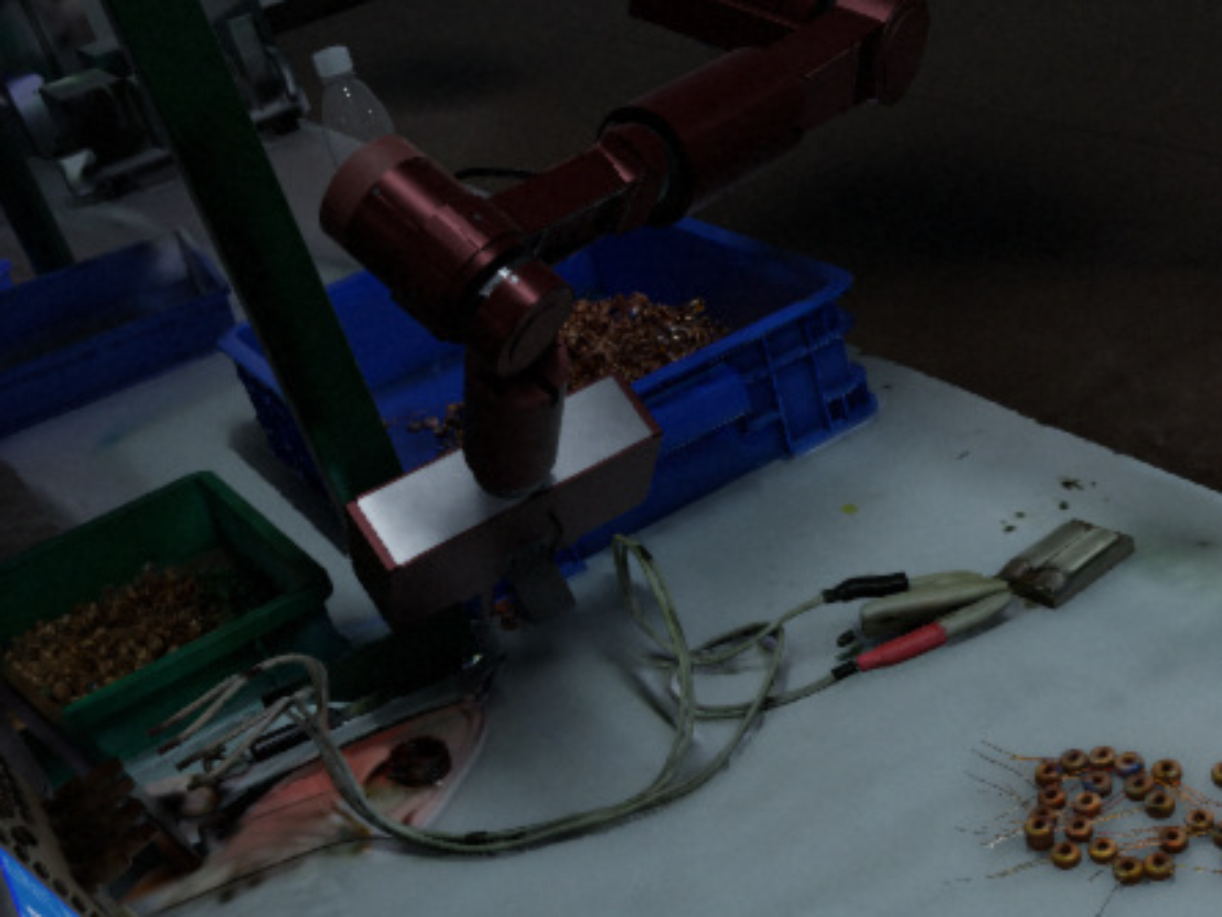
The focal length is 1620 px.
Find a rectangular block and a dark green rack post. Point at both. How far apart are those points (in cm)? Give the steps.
Rectangular block: pixel (1080, 560), depth ≈ 86.5 cm
Dark green rack post: pixel (194, 119), depth ≈ 76.8 cm
Difference in the image plane ≈ 48.1 cm
Depth difference = 86.5 - 76.8 = 9.7 cm
Distance = √(difference in the image plane² + depth difference²) = √(48.1² + 9.7²) = 49.1 cm
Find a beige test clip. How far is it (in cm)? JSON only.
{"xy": [961, 593], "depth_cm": 85.1}
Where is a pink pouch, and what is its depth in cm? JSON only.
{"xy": [309, 794], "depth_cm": 85.3}
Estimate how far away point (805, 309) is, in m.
1.021
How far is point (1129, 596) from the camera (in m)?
0.854
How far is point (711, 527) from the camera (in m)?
1.018
